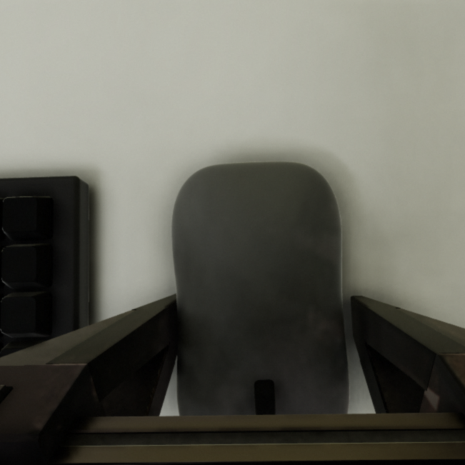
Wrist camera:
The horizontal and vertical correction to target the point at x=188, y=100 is 1.3 in to the left and 2.7 in up.
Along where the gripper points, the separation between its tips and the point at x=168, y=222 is 1.1 in.
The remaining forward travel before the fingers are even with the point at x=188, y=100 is 2.3 in.
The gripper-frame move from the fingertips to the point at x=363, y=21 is 1.7 in to the right, 3.9 in up and 3.0 in forward.
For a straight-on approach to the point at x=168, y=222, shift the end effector 1.6 in to the left and 0.9 in up.
